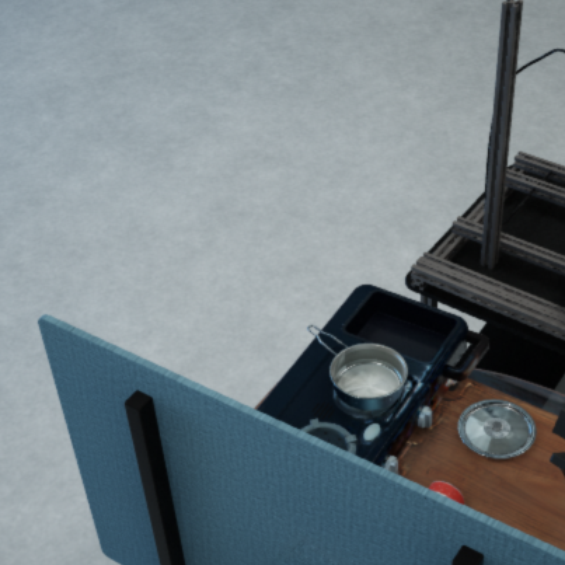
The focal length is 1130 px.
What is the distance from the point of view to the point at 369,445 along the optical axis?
138.2 centimetres

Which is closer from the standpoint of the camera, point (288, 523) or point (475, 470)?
point (288, 523)

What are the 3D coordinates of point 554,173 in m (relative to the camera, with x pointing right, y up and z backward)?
(0.434, 0.174, -1.800)

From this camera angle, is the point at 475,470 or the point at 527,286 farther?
the point at 527,286

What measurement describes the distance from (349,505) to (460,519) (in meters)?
0.126

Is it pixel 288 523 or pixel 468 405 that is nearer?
pixel 288 523

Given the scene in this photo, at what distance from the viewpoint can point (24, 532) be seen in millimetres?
2208

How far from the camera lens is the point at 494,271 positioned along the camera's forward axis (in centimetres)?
168.6

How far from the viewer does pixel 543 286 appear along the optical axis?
1655mm

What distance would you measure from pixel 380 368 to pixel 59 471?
107.2 centimetres

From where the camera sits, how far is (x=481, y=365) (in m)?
1.824

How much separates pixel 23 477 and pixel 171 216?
0.872 meters

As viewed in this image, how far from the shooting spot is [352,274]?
8.922ft

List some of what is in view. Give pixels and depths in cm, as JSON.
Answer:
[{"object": "silver lid", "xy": [502, 429], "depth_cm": 143.5}, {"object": "silver pan", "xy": [384, 375], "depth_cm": 145.1}]

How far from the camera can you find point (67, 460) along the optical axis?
7.667 ft

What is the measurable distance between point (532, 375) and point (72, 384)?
847 mm

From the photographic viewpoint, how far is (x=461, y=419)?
1451 millimetres

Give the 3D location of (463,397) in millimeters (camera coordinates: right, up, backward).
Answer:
(238, -151, -1485)
